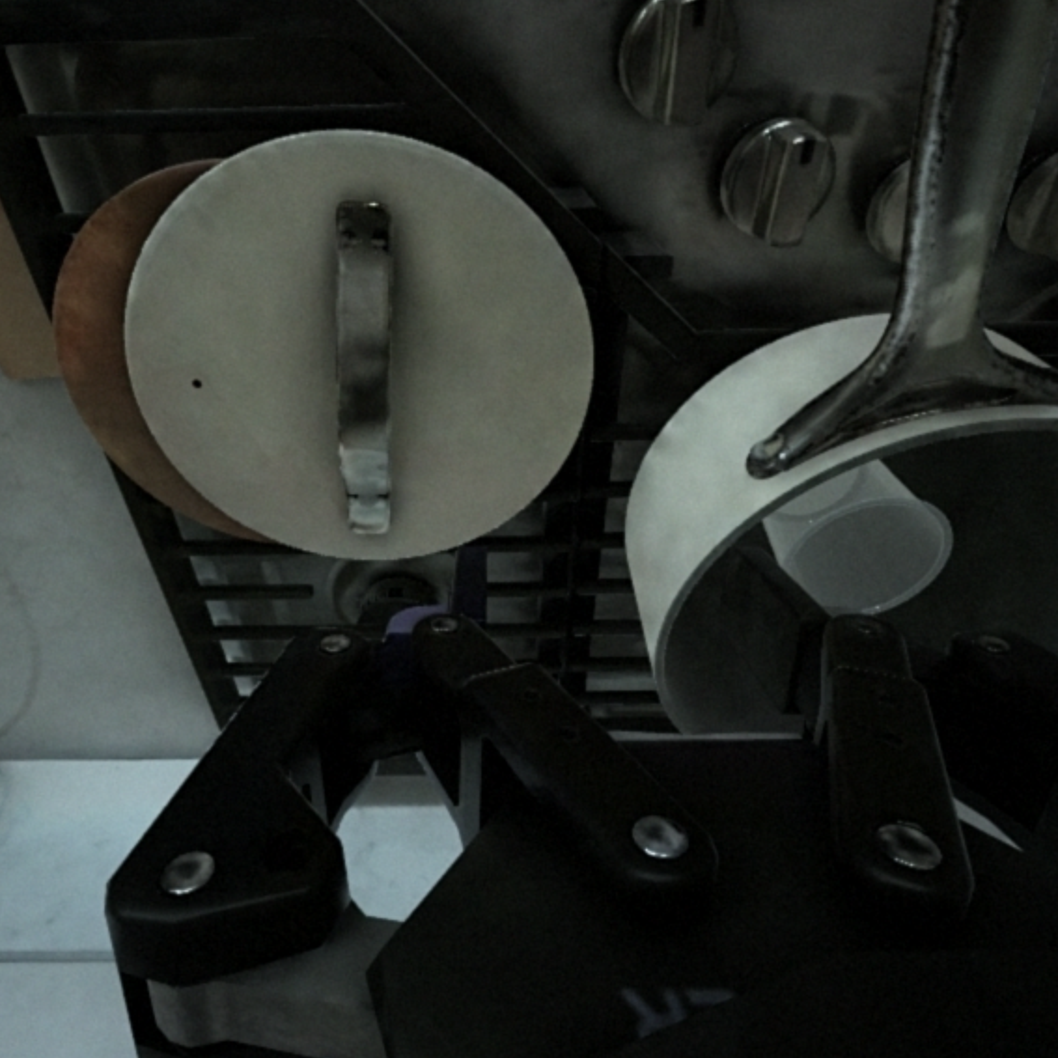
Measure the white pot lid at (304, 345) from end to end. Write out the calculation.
Physical size ≈ 19.6 cm
Edge pixels: (125, 345), (592, 345)
Apparent size = 592 - 125 = 467 px
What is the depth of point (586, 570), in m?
0.412
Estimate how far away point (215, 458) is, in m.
0.328
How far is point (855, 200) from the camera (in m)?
0.317
